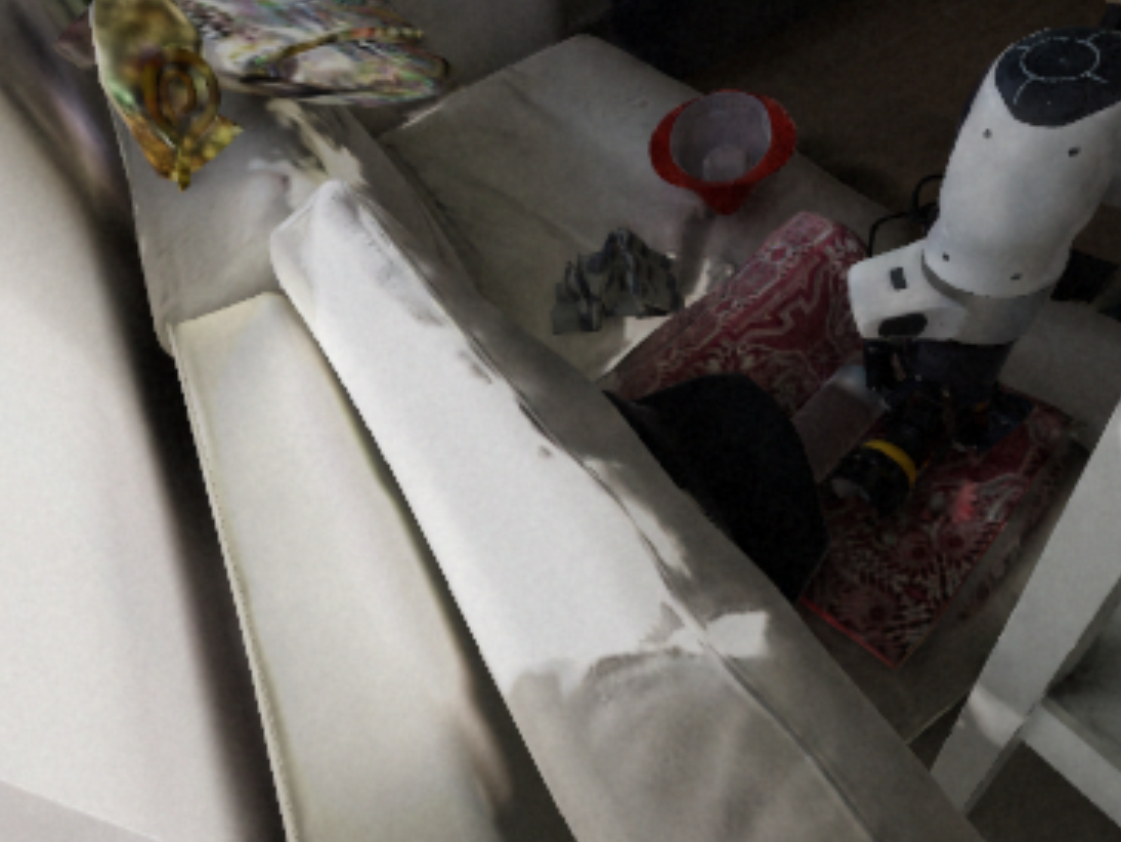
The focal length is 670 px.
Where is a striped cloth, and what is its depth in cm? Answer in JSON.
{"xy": [581, 290], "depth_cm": 94.3}
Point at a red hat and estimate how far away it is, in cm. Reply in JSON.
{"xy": [747, 124], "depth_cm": 106.5}
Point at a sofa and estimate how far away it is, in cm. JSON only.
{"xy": [609, 591], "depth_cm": 34.8}
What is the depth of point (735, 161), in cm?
105.5
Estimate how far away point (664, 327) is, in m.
0.755
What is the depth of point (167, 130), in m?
0.646
